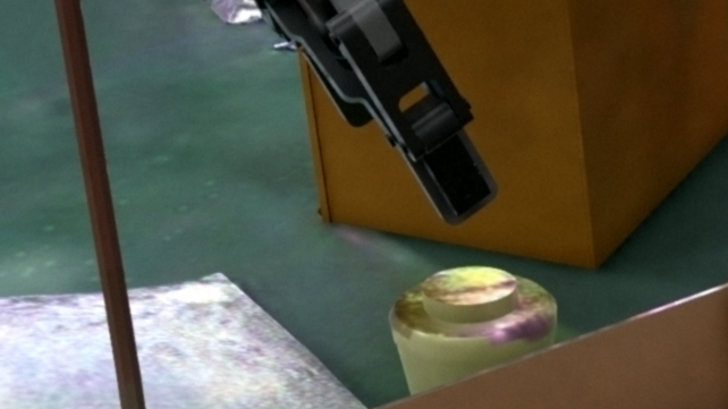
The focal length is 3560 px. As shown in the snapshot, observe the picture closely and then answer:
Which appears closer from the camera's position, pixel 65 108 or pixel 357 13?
pixel 357 13

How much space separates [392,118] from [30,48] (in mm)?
477

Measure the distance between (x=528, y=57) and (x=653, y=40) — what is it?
68mm

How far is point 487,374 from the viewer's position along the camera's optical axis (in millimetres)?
1193

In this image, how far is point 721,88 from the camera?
144.9cm

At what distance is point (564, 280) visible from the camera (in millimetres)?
1375

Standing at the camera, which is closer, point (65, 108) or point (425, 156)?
point (425, 156)

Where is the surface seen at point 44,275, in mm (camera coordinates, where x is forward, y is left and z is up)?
(1427, 128, -29)

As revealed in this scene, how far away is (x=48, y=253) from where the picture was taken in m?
1.44

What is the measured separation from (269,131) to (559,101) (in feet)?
0.67

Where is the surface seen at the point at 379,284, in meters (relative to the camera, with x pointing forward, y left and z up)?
(1.389, -0.006, -0.031)

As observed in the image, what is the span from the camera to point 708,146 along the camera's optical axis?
4.747 ft

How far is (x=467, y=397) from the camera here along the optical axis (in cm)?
119.1

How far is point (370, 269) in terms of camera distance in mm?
1401

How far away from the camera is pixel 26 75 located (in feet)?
5.21

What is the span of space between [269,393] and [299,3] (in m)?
0.16

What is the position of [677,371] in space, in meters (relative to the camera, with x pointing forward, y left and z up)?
(1.224, -0.108, -0.057)

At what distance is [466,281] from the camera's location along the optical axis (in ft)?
4.24

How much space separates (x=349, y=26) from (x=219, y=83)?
41.5 cm

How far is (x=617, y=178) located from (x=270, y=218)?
0.15 m
